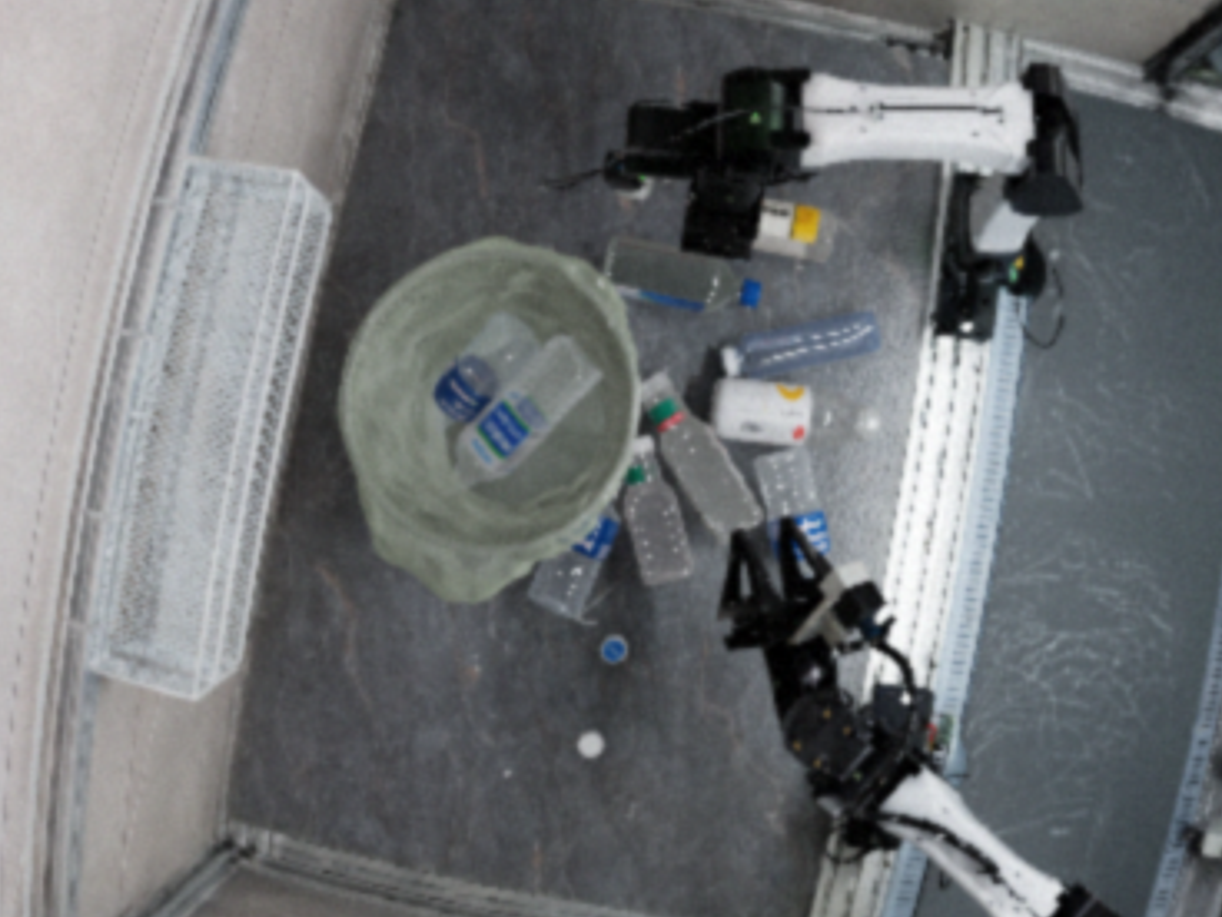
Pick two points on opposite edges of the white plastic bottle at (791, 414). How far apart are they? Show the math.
Real size: about 17.7 cm
Edge pixels: (711, 406), (866, 422)
Size in pixels = sqrt((866 - 711)^2 + (422 - 406)^2) = 156 px
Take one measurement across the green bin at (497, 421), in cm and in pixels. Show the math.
Real size: about 28.3 cm
Edge pixels: (451, 249), (535, 560)
Size in pixels = sqrt((535 - 451)^2 + (560 - 249)^2) = 322 px
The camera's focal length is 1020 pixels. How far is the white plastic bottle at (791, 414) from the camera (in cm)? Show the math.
Depth = focal length * real size / size in pixels = 1020 * 17.7 / 156 = 115.7 cm
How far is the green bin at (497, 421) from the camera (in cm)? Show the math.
Depth = focal length * real size / size in pixels = 1020 * 28.3 / 322 = 89.6 cm
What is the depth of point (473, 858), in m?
1.08
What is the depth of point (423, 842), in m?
1.08
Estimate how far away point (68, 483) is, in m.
0.72
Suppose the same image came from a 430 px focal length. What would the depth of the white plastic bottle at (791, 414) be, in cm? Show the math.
Depth = focal length * real size / size in pixels = 430 * 17.7 / 156 = 48.8 cm
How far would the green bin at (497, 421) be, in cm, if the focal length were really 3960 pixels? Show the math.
Depth = focal length * real size / size in pixels = 3960 * 28.3 / 322 = 348.0 cm
